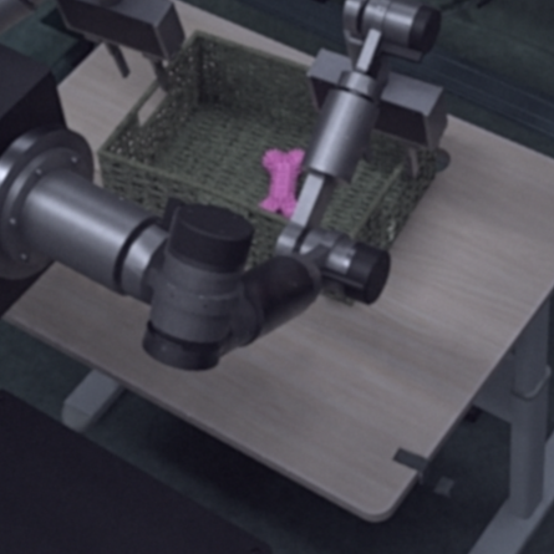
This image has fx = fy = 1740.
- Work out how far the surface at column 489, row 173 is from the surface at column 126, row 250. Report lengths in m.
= 0.90
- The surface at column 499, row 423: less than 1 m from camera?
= nope
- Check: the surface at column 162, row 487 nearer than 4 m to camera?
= yep
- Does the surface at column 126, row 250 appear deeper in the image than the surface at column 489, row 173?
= nope
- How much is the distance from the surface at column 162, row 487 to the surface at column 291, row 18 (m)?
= 1.33
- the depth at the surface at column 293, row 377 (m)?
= 2.18
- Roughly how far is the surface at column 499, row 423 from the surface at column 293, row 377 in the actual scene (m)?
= 0.76
